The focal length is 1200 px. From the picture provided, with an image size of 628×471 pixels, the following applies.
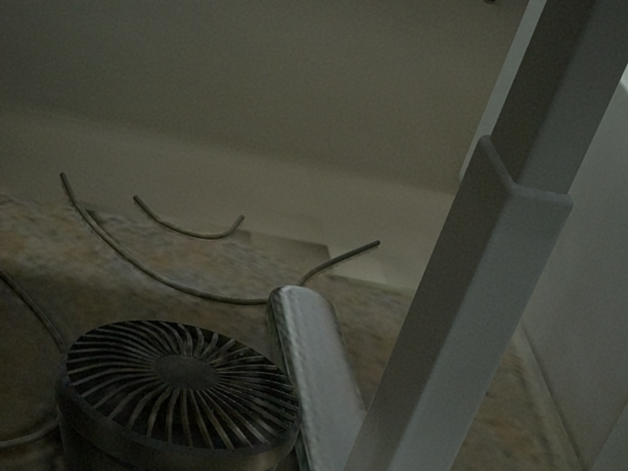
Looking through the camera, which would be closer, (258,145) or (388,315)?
(388,315)

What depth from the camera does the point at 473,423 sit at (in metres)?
1.222

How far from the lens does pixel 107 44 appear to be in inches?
68.58

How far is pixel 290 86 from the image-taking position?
5.942 ft

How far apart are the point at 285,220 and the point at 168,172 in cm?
15.6

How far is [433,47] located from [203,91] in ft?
1.942

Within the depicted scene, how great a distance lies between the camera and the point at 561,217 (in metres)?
0.792

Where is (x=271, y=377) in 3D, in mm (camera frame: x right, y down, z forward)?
(-37, 123, 1046)

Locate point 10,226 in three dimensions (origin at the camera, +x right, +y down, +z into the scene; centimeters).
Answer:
(-32.1, -1.0, 127.8)

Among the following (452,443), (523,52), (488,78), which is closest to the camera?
(452,443)

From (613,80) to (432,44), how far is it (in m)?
1.432

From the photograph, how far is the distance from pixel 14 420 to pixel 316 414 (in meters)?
0.267

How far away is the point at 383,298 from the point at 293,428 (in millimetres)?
408

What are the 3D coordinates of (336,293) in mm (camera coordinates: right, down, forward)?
(25, 66, 1354)

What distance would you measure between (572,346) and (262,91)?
2.238 feet

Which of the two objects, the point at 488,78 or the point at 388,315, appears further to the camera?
the point at 488,78

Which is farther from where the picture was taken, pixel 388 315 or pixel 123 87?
pixel 123 87

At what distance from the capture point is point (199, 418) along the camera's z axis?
94.7 cm

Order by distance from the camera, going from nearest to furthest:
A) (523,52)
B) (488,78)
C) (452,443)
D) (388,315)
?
(452,443)
(388,315)
(523,52)
(488,78)

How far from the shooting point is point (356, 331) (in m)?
1.302

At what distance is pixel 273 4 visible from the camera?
208.9cm

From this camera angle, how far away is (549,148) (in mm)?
769

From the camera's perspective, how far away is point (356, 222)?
59.50 inches
